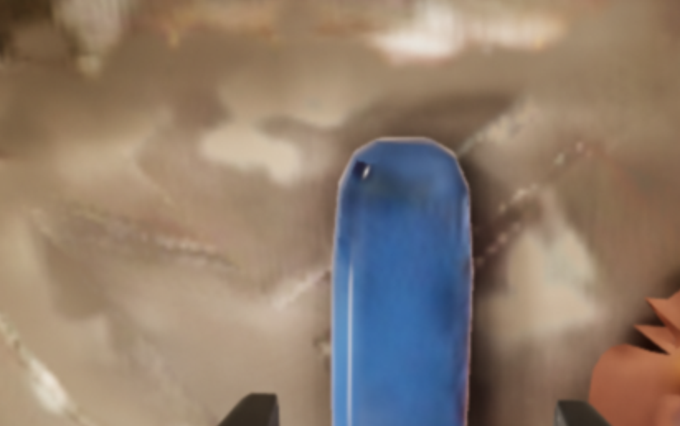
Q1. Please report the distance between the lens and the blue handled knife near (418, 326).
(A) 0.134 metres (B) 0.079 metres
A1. A

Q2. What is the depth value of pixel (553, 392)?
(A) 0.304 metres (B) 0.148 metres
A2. B

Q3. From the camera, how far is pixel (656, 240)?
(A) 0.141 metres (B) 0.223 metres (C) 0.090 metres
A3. A

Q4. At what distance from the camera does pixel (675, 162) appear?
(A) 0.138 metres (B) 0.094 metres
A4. A

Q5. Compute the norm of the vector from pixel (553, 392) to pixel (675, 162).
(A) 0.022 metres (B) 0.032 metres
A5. B

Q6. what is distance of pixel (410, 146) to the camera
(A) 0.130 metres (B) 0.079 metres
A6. A

